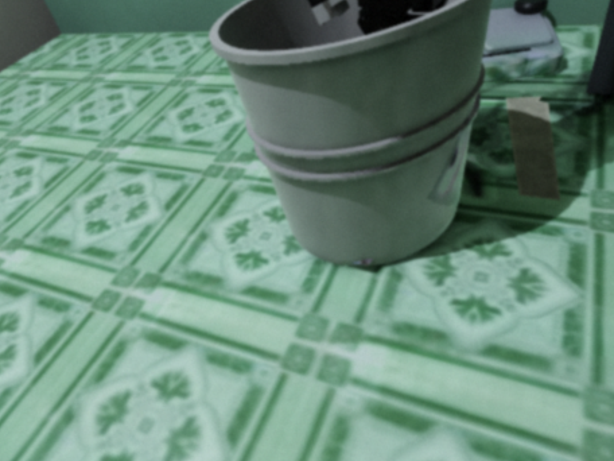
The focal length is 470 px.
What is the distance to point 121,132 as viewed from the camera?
1.022m

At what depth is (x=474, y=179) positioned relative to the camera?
722 mm

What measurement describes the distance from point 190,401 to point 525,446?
34.6 centimetres

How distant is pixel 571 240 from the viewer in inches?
24.02

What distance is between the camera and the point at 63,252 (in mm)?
760

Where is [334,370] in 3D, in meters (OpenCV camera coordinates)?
(0.031, 0.157, 0.533)

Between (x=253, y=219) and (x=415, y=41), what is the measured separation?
403 millimetres

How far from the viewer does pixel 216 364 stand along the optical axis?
1.845 ft

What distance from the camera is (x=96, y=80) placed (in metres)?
1.263

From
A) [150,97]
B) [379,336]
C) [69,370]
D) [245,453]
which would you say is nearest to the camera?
[245,453]

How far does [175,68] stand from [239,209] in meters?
0.649

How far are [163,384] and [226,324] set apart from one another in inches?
4.09

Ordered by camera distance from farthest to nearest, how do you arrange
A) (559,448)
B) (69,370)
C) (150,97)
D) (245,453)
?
(150,97)
(69,370)
(245,453)
(559,448)

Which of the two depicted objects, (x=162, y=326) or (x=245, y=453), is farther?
(x=162, y=326)

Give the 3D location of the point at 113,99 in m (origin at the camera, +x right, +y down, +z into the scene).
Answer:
(-0.480, -0.326, 1.156)

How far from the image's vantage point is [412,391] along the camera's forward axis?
50.1cm

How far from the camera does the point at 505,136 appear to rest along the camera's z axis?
2.574ft

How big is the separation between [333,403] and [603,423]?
254 millimetres

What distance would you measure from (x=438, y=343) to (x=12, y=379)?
0.533 meters

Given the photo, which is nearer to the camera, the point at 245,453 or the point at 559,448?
the point at 559,448

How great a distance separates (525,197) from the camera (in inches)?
26.69

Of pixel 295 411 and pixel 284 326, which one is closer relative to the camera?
pixel 295 411

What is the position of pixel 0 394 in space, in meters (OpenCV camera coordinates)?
(-0.386, 0.206, 0.581)
